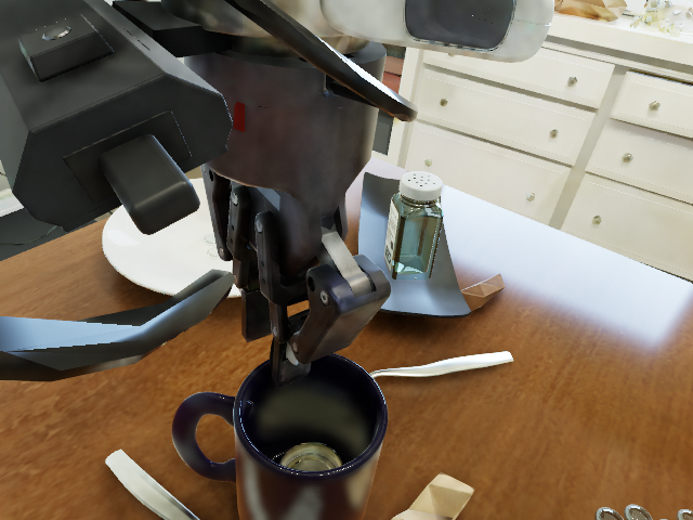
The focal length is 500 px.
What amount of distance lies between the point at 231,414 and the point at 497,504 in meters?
0.193

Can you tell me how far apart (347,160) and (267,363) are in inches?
5.72

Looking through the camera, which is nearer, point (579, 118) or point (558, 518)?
point (558, 518)

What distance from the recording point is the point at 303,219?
19.3 cm

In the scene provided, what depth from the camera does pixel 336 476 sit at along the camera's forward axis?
0.237 metres

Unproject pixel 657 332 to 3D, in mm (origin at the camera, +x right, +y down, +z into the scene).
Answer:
(312, 72, 497)

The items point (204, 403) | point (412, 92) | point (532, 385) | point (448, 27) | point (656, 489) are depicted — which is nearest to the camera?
point (448, 27)

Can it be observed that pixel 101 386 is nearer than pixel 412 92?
Yes

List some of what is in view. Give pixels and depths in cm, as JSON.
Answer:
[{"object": "metal spoon", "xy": [422, 369], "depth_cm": 40.7}, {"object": "brown faceted block", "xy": [482, 295], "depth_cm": 48.4}, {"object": "container", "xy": [407, 225], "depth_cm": 46.3}, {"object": "metal fork", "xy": [141, 484], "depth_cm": 31.1}]

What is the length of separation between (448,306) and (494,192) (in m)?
1.714

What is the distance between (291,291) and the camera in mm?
229

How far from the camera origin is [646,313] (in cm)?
52.0

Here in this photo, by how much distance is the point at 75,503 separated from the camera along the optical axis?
0.306 meters

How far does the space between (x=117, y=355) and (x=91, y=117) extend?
66 mm

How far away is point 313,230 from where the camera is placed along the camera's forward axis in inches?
7.62

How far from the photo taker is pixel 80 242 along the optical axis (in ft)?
1.685

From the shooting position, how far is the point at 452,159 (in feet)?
6.856

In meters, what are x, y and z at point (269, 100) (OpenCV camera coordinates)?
(-0.025, -0.053, 0.163)
